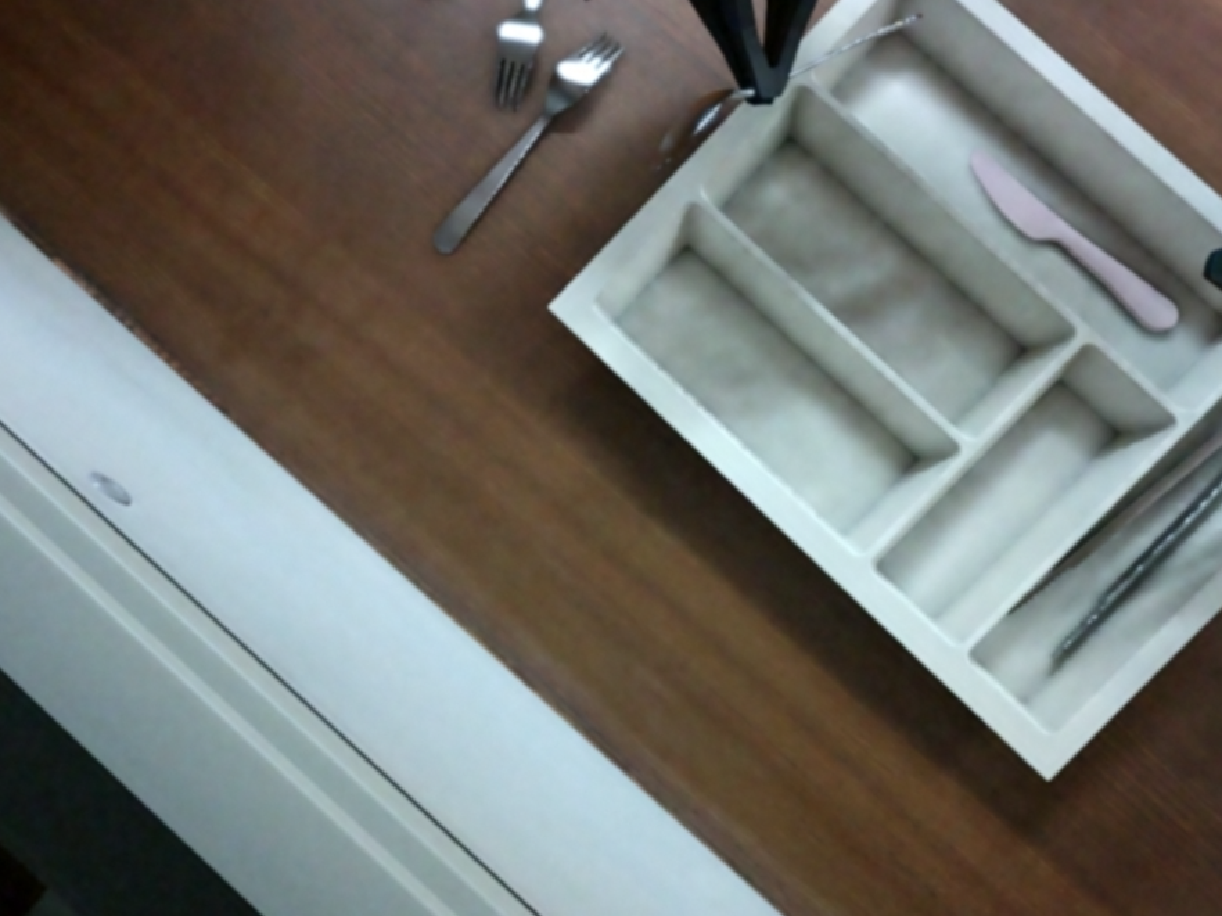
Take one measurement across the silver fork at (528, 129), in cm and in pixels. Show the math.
Physical span ≈ 18.6 cm
Edges: (432, 242), (608, 37)
Span in pixels = √((608 − 432)² + (242 − 37)²) = 270 px
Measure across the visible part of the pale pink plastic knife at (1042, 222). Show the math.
Physical span ≈ 16.9 cm
Edges: (970, 164), (1170, 327)
Span in pixels = √((1170 − 970)² + (327 − 164)²) = 258 px
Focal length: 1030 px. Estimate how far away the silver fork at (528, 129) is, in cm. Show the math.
Depth = focal length × physical span ÷ span in pixels = 1030 × 18.6 ÷ 270 = 71.0 cm
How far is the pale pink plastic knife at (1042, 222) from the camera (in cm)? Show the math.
Depth = focal length × physical span ÷ span in pixels = 1030 × 16.9 ÷ 258 = 67.5 cm
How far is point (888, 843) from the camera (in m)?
0.693
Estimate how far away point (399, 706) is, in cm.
44.5
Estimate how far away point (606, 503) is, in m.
0.714
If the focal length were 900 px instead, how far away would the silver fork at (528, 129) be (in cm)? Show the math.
Depth = focal length × physical span ÷ span in pixels = 900 × 18.6 ÷ 270 = 62.0 cm
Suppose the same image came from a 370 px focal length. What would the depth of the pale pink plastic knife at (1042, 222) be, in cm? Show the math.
Depth = focal length × physical span ÷ span in pixels = 370 × 16.9 ÷ 258 = 24.2 cm
